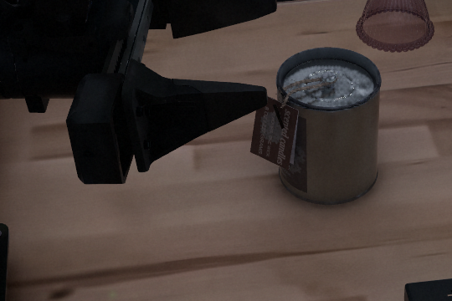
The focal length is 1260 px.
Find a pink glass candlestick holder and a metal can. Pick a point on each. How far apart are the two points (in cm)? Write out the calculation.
Pink glass candlestick holder: pixel (395, 26), depth ≈ 108.4 cm
Metal can: pixel (334, 148), depth ≈ 91.0 cm
Gap in the image plane ≈ 12.2 cm
Depth gap = 108.4 - 91.0 = 17.4 cm
Distance = √(gap in the image plane² + depth gap²) = √(12.2² + 17.4²) = 21.3 cm
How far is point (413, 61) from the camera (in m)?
1.08
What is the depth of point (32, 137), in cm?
101.8
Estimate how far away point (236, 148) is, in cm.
100.0
